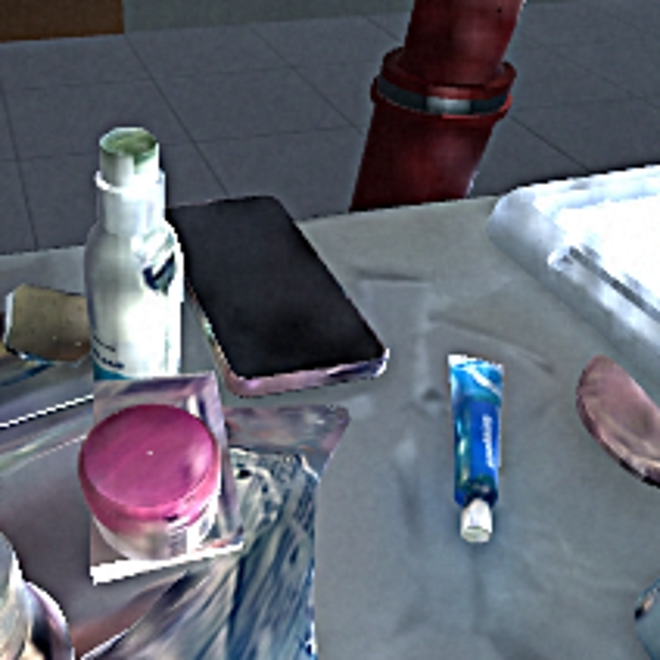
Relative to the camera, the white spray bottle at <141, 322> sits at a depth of 247 mm.
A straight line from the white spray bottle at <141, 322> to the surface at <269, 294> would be 106 mm long.
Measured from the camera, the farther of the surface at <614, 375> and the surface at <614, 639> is the surface at <614, 375>.
